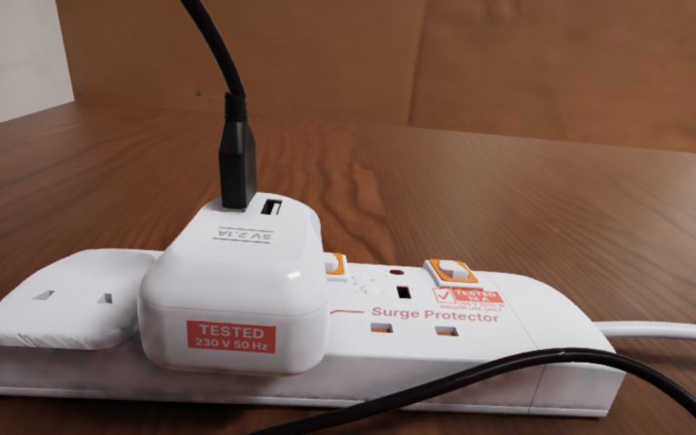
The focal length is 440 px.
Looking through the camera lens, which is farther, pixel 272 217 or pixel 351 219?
pixel 351 219

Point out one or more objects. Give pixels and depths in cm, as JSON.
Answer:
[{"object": "white charger", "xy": [245, 288], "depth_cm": 10.8}, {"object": "black charger cable", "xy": [644, 370], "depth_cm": 12.6}, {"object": "black usb plug", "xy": [243, 178], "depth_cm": 13.1}]

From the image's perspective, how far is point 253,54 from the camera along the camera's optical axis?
51.5cm

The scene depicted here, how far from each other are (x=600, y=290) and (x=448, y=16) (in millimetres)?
394

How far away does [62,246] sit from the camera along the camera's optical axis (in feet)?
0.72

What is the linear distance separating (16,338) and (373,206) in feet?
0.73

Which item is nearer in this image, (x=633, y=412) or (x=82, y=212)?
(x=633, y=412)

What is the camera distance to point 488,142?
0.53m

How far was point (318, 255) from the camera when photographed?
128 millimetres

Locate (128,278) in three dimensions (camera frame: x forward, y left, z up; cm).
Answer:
(14.7, 7.4, -2.1)

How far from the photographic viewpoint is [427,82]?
0.55 metres

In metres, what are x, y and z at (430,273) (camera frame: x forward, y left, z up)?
(0.184, -0.034, -0.023)

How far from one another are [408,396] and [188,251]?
0.07 metres

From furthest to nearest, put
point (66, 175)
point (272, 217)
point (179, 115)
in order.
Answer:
1. point (179, 115)
2. point (66, 175)
3. point (272, 217)

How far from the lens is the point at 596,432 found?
145 mm

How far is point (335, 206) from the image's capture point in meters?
0.30

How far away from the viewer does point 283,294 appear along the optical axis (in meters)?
0.11

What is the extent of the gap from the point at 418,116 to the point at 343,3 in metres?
0.16
